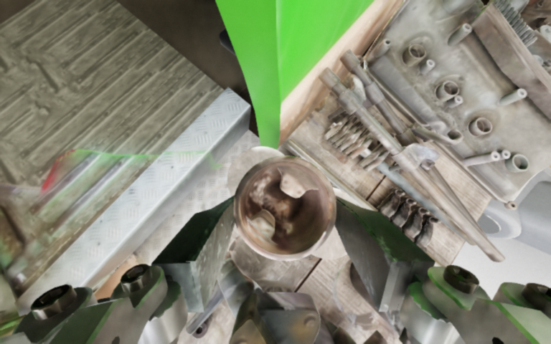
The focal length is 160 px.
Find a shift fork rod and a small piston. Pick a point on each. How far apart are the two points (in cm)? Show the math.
Shift fork rod: at (430, 135), depth ~ 20.6 cm
Small piston: at (293, 225), depth ~ 11.9 cm
Offset across the image ~ 20.2 cm
Depth offset = 20.6 - 11.9 = 8.7 cm
Straight-line distance = sqrt(offset across the image**2 + depth offset**2) = sqrt(20.2**2 + 8.7**2) = 22.0 cm
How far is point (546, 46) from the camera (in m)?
0.256
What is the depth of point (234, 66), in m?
0.437
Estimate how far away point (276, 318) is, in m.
0.155
